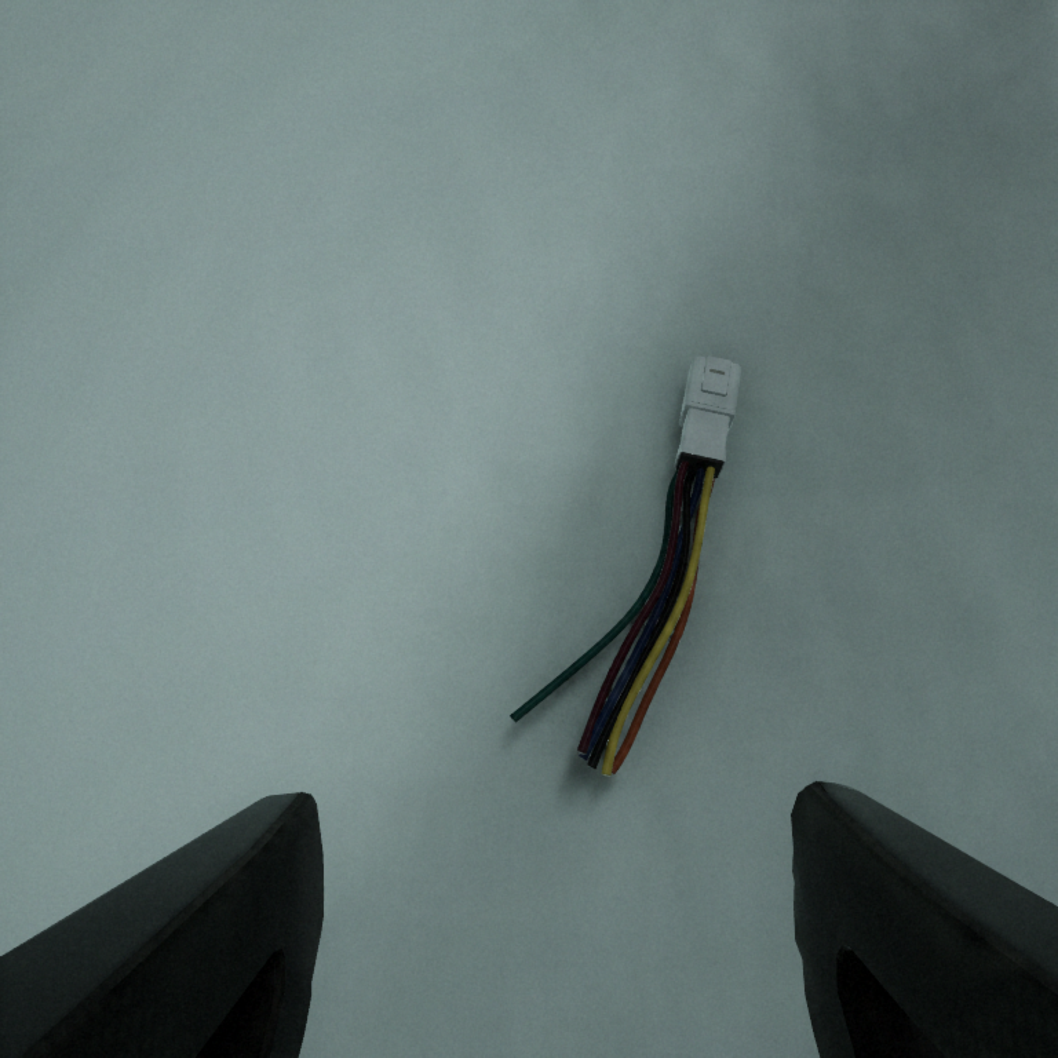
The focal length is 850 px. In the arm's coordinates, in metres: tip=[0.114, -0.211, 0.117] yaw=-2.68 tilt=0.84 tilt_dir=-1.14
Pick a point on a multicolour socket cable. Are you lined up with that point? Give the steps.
Multicolour socket cable: at (706, 422)
Spot straight below the gripper: (531, 891)
Offset right in the image ≈ 0.036 m
Offset up in the image ≈ 0.090 m
Image right, in the arm's axes = (cos(yaw), sin(yaw)) = (cos(-2.68), sin(-2.68)) = (-0.895, -0.445)
Image up, in the arm's axes = (-sin(yaw), cos(yaw)) = (0.445, -0.895)
Move = offset right × image right + offset up × image up = 0.036 × (-0.895, -0.445) + 0.090 × (0.445, -0.895) = (0.008, -0.097) m
Goal = tip + move = (0.114, -0.211) + (0.008, -0.097) = (0.122, -0.308) m
Distance to move = √(0.008² + (-0.097)²) = 0.097 m
Lined up (within 0.02 m)? 0.097 ≥ 0.02, so no
